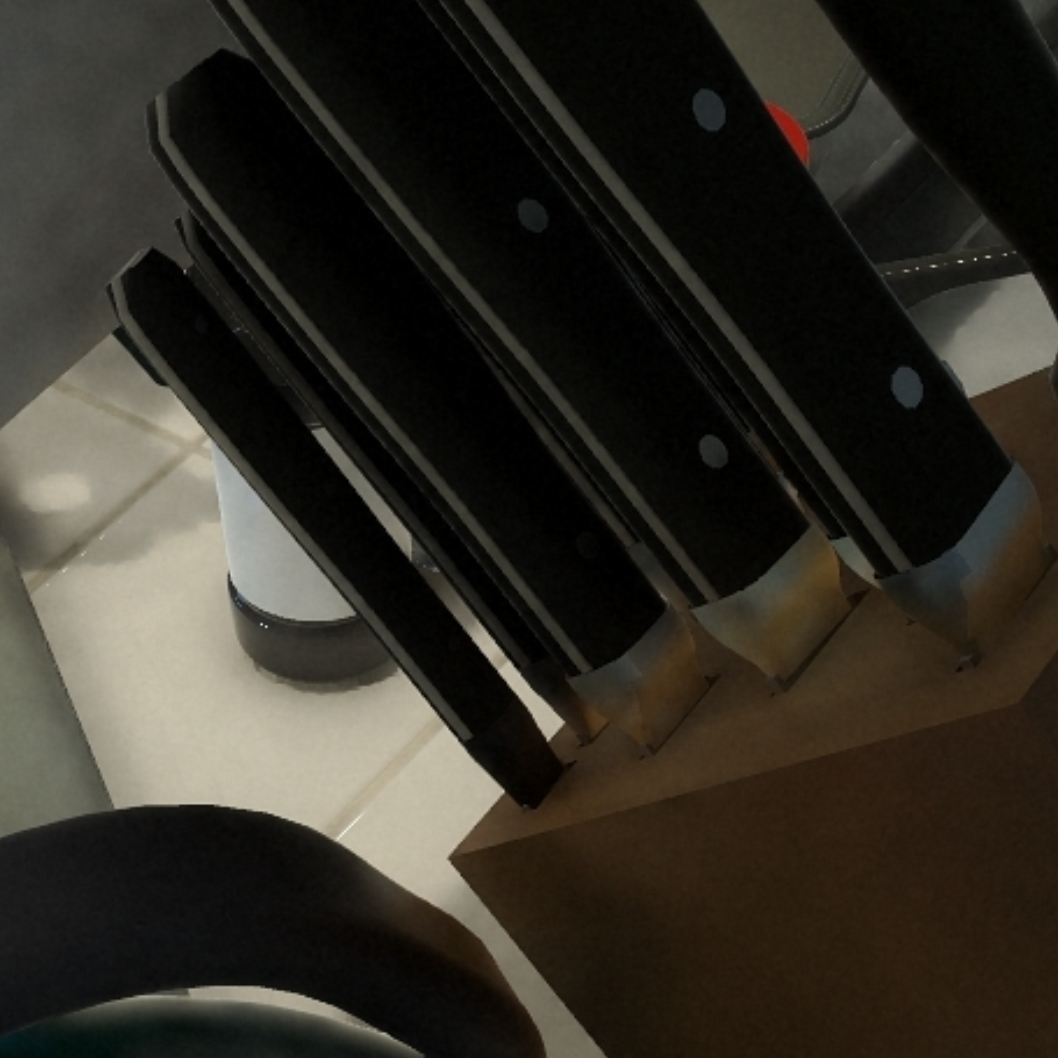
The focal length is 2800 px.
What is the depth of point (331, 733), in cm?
64.6
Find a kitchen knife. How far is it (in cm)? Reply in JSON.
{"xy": [301, 489], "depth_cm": 42.0}
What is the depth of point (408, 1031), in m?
0.382
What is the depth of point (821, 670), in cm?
39.7
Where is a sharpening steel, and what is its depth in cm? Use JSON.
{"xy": [966, 115], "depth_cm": 37.7}
